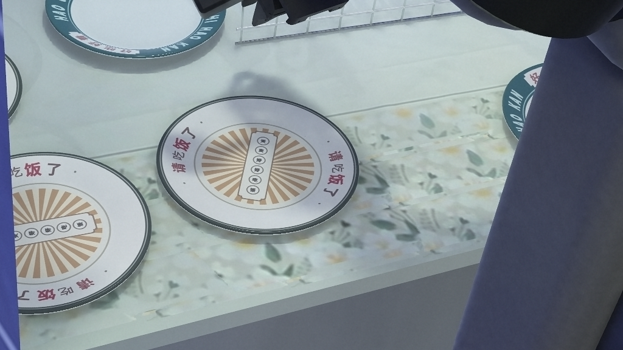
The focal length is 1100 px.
(1) how about the orange sunburst plate seen at (212, 146), is it farther than 60 centimeters from the camera
Solution: yes
(2) Give me the depth of the metal wire plate rack seen at (319, 17).
Solution: roughly 113 centimeters
(3) Tell me the distance from the viewpoint to the spot at pixel (125, 191).
Solution: roughly 94 centimeters
(4) Say the depth of the spot at pixel (564, 215).
Solution: roughly 55 centimeters
(5) Does the camera see the spot at pixel (320, 213) from a shorter distance than the spot at pixel (125, 19)?
Solution: yes
